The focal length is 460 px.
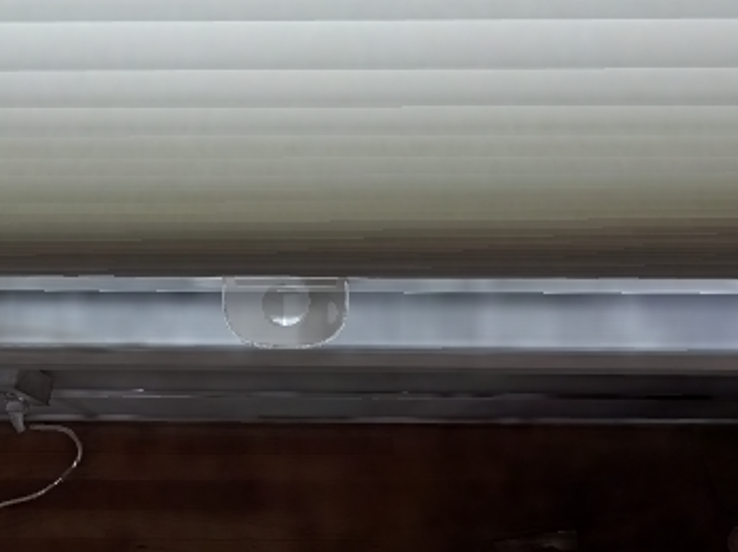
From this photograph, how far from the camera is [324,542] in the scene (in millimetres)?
835

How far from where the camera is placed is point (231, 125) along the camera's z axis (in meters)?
0.118

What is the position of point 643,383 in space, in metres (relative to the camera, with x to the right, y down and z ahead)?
(0.446, 0.194, 0.860)

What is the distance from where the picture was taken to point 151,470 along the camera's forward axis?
83.3 cm

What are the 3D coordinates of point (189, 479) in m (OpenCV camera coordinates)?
(-0.375, 0.414, 0.840)

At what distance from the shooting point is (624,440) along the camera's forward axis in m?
1.049

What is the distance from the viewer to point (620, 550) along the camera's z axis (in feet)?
3.064

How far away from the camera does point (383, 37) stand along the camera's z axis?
0.355ft

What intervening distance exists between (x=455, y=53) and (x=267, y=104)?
44 millimetres

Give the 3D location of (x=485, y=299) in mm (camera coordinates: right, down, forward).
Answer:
(51, 14, 234)

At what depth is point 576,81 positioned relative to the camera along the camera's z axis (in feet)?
0.410

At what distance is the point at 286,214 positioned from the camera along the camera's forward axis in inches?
6.27

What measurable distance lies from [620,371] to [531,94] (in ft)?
1.141

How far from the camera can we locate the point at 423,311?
226mm
